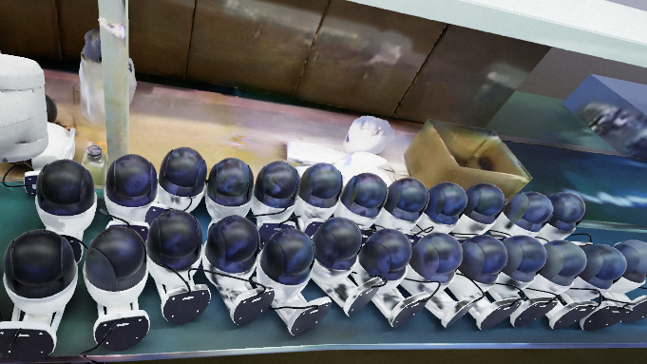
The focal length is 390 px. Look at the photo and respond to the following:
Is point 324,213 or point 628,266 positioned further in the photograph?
point 628,266

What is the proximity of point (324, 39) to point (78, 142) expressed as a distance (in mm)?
796

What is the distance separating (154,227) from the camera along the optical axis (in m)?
0.617

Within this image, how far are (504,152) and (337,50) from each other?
0.585 meters

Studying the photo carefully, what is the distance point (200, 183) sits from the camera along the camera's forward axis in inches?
30.51

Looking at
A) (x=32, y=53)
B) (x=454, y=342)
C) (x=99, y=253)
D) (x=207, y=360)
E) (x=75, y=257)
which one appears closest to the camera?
(x=99, y=253)

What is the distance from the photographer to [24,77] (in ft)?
1.195

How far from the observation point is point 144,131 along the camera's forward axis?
97.2 centimetres

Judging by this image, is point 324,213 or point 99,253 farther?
point 324,213

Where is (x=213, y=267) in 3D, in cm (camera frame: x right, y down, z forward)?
(-20.8, 15.8, 67.5)

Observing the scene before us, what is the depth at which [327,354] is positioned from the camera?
1.556m

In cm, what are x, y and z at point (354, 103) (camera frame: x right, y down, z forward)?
(8.6, -27.8, 145.6)

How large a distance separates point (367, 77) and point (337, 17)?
24.2 cm

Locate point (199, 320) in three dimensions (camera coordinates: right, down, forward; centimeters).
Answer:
(-23.8, 26.1, 67.6)

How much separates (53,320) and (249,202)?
433 millimetres

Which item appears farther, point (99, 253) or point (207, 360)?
point (207, 360)

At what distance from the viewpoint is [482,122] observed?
1.654 metres

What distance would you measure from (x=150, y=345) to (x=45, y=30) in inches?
37.76

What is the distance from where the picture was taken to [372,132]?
1.209 meters

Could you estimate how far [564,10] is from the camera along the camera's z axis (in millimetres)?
996

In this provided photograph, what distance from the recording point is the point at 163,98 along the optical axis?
1106 millimetres

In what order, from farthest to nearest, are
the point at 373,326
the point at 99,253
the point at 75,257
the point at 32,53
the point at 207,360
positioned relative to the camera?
the point at 207,360 → the point at 32,53 → the point at 373,326 → the point at 75,257 → the point at 99,253

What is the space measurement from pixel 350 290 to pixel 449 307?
0.722 feet
